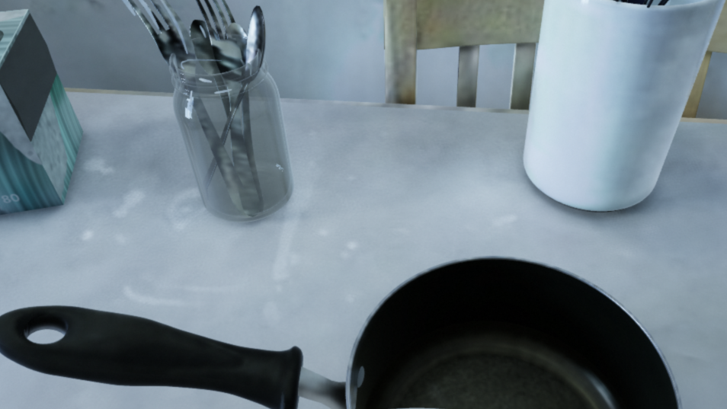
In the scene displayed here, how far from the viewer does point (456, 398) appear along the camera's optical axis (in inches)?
14.47

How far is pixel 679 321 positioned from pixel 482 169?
0.21 metres

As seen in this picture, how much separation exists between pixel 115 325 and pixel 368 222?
0.24 meters

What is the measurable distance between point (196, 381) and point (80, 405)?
150 mm

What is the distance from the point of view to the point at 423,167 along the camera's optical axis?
0.54 metres

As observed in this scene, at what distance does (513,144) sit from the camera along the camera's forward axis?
0.56 meters

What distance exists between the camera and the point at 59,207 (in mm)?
529

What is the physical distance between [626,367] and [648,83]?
192 millimetres

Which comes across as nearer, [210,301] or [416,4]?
[210,301]

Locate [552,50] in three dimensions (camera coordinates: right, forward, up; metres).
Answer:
(0.138, 0.421, 0.112)

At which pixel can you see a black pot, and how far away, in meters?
(522, 349), 0.388 meters

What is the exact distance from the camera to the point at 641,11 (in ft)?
1.18

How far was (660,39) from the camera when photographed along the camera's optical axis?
36.9 centimetres

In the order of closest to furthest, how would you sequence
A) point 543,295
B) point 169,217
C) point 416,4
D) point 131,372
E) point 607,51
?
point 131,372 → point 543,295 → point 607,51 → point 169,217 → point 416,4

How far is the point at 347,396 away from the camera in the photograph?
11.45 inches

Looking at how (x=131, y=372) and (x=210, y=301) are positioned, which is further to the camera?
(x=210, y=301)

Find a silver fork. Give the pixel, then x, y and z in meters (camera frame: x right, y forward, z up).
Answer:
(178,44), at (-0.133, 0.436, 0.116)

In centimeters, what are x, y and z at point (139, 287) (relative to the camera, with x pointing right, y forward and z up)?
(-16.6, 45.7, -6.2)

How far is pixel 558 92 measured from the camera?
0.43 meters

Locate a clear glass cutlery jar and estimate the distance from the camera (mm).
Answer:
[236,129], 435 mm
